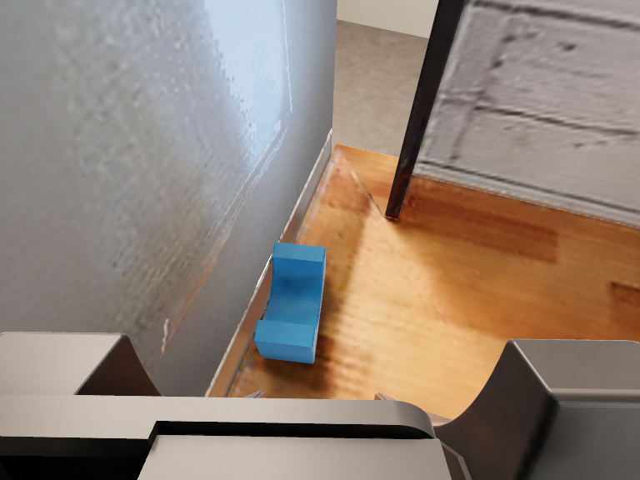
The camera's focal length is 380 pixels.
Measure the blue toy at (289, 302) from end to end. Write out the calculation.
Physical span ≈ 6.4 cm
Opposite edges: (282, 359), (297, 244)
Span in pixels = sqrt((297 - 282)^2 + (359 - 244)^2) = 116 px
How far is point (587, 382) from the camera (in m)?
0.044
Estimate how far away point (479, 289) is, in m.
0.236
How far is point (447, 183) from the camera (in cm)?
28.3
